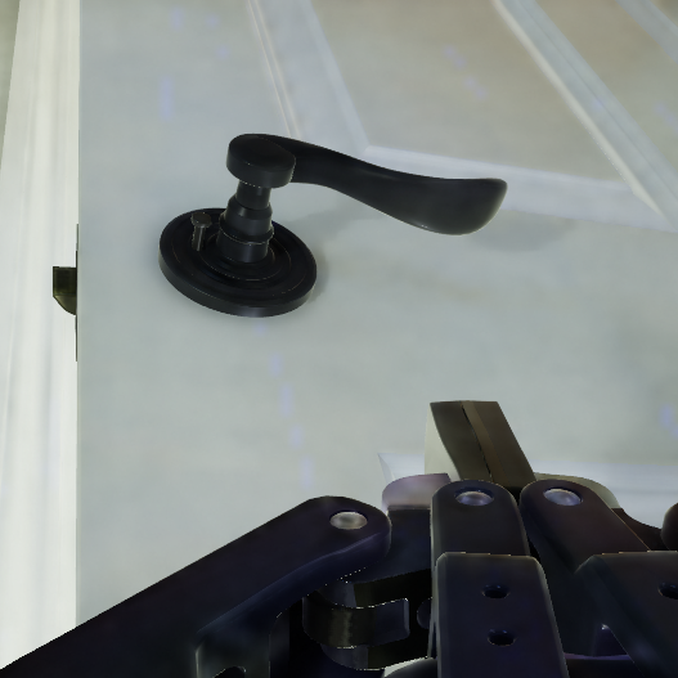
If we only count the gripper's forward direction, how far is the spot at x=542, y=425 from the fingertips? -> About 6.4 in, forward only.
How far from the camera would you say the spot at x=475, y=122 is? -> Maybe 20.9 in.
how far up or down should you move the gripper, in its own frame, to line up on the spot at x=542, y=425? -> The gripper should go 2.5 in down.
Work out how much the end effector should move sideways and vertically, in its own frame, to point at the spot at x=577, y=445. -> Move 3.0 in right and 2.7 in down.
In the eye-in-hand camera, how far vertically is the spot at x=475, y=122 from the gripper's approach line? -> About 1.2 in up.
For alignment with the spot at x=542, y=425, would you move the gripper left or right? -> Looks like right.
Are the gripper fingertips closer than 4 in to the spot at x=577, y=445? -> Nope.
